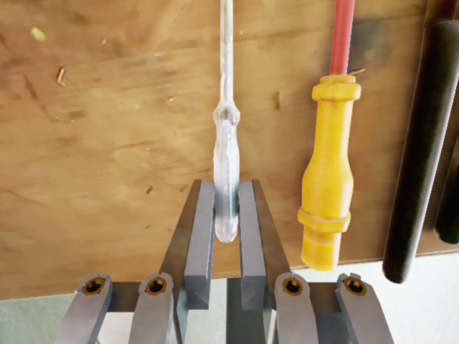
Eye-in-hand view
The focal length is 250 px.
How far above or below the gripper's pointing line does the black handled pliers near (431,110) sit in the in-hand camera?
up 4.3 cm
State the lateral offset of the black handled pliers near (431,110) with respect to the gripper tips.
right 11.5 cm
